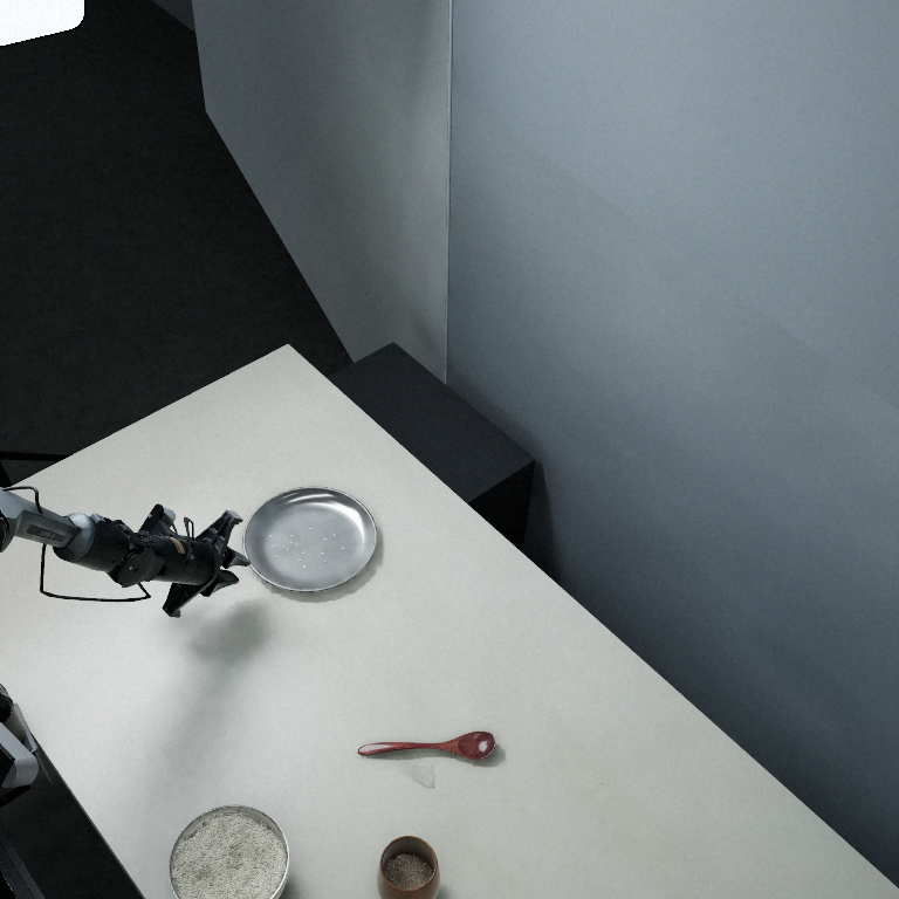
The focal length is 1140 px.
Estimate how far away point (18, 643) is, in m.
1.563
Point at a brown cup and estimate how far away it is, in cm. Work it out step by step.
Location: (418, 871)
Endpoints: (378, 867), (438, 867)
Size in the image = 438 − 378 = 60 px
True size ≈ 6.8 cm
Depth = focal length × true size / size in the image = 1140 × 6.8 / 60 = 129.2 cm
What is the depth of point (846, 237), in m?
1.318
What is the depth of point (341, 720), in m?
1.503
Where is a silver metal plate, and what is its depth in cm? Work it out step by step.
Location: (299, 560)
Endpoints: (242, 539), (378, 539)
Size in the image = 378 − 242 = 136 px
True size ≈ 19.9 cm
Depth = focal length × true size / size in the image = 1140 × 19.9 / 136 = 166.8 cm
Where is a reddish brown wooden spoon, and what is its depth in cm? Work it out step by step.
Location: (479, 745)
Endpoints: (365, 745), (495, 745)
Size in the image = 495 − 365 = 130 px
True size ≈ 16.8 cm
Depth = focal length × true size / size in the image = 1140 × 16.8 / 130 = 147.3 cm
